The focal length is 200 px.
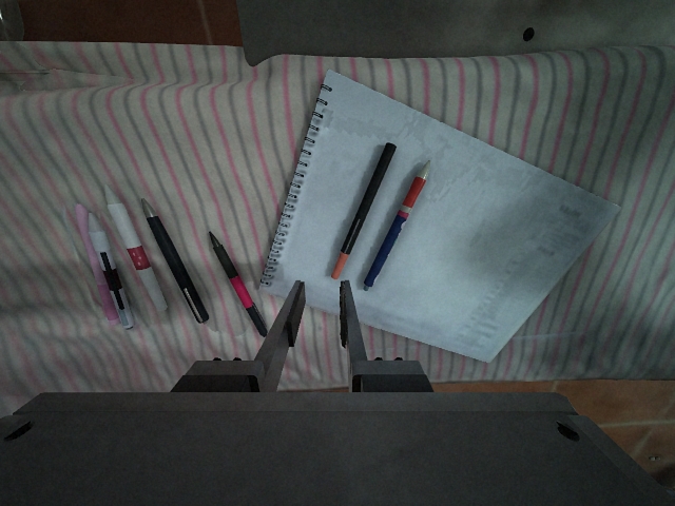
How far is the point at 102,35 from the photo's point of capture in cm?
50.0

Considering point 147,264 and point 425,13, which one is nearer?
point 425,13

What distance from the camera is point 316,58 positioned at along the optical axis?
17.2 cm

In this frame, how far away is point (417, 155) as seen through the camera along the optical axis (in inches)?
6.86

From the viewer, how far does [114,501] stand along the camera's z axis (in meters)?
0.041

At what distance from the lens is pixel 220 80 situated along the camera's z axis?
0.625 ft

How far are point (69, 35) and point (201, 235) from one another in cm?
80.9

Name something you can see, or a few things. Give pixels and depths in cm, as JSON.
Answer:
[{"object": "navy pen", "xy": [406, 212], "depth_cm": 18.1}, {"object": "spiral notebook", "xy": [539, 221], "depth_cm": 19.5}, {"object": "white pen", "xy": [120, 296], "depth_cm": 22.2}, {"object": "black pen", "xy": [171, 256], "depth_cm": 20.2}]

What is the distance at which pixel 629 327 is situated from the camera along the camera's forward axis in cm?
24.2

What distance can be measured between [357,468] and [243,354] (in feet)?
0.851

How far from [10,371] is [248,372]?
1.398 feet

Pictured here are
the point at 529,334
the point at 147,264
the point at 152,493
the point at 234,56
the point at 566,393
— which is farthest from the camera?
the point at 566,393

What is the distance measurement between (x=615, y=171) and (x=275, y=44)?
0.334m

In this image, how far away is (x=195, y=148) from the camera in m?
0.179

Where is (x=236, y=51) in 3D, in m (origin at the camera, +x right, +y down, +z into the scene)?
(-0.095, -0.190, 0.187)

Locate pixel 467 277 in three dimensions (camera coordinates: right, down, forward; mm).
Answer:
(141, 27, 215)

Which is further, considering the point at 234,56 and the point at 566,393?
the point at 566,393

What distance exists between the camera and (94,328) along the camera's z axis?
0.245 metres
